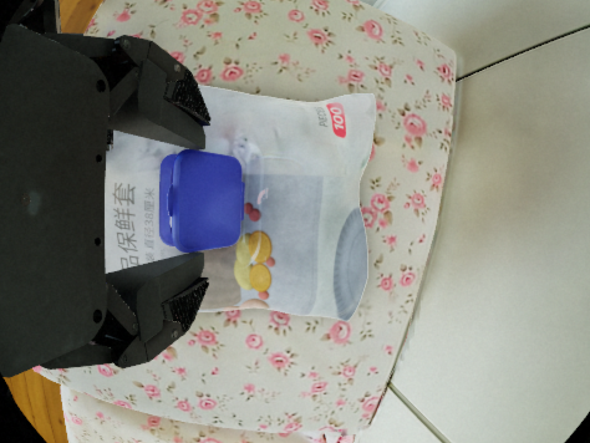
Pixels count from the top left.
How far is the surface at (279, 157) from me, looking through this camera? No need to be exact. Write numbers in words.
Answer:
Twenty-one centimetres
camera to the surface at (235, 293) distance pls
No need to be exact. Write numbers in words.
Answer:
Twenty-two centimetres
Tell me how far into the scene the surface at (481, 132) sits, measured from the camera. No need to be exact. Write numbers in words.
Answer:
Twenty-six centimetres
